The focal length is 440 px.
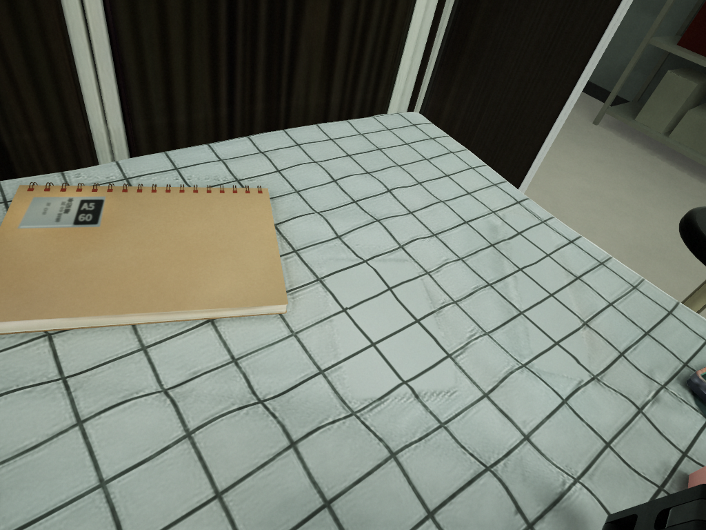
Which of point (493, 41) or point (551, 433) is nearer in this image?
point (551, 433)

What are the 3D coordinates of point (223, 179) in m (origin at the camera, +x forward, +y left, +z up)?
(0.447, 0.132, 0.087)

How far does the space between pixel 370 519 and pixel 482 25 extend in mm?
1453

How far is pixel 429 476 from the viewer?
26.7 centimetres

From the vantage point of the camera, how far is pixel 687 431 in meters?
0.334

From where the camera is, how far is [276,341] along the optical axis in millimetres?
322

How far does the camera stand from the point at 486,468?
0.899 ft

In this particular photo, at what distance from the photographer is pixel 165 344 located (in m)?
0.303

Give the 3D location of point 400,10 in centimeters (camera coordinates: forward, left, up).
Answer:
(75.4, -8.2, 43.9)

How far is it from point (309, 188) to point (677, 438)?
384mm

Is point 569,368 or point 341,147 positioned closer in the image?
point 569,368

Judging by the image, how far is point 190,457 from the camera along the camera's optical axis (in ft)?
0.822

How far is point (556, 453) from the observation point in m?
0.301

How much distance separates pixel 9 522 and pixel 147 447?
0.066 metres

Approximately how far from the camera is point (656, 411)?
339 mm

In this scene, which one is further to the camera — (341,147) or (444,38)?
(444,38)

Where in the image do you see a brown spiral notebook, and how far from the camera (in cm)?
[147, 262], 33.4 cm

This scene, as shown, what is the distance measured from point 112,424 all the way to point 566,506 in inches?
10.88
